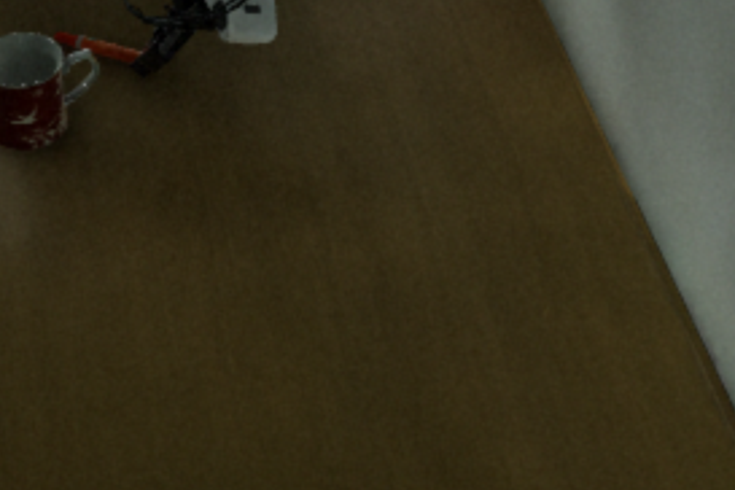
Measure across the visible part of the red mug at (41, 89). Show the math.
Actual span ≈ 12.6 cm
Edge pixels: (32, 32), (50, 145)
Span in the image = √((50 - 32)² + (145 - 32)²) = 114 px
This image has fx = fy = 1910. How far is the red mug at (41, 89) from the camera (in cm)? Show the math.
Depth = focal length · actual span / span in the image = 1910 · 12.6 / 114 = 211.1 cm
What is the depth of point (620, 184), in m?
2.089
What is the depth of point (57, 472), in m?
1.777
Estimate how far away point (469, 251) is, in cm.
200.6
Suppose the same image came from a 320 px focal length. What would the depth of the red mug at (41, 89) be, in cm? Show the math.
Depth = focal length · actual span / span in the image = 320 · 12.6 / 114 = 35.4 cm
